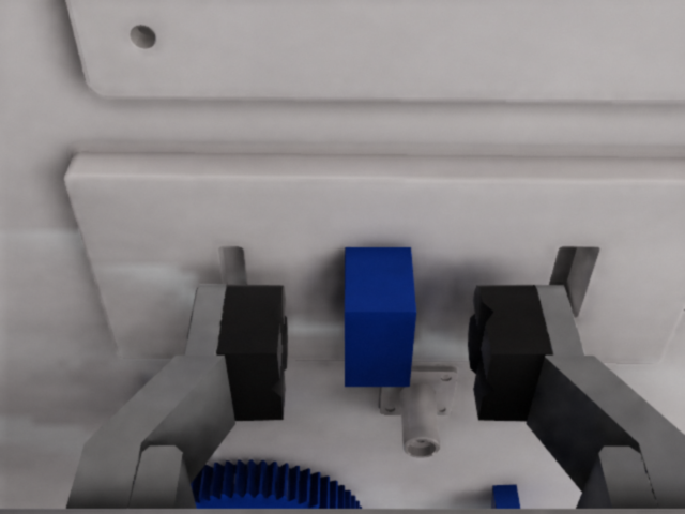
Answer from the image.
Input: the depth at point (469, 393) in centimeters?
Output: About 18.8 centimeters.
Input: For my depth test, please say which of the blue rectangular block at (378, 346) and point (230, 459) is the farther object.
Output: Point (230, 459).
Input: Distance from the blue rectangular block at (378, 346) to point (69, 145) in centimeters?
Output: About 6.5 centimeters.
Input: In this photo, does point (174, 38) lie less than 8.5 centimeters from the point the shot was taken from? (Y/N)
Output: N.
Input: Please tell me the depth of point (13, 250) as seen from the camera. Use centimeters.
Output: About 15.6 centimeters.
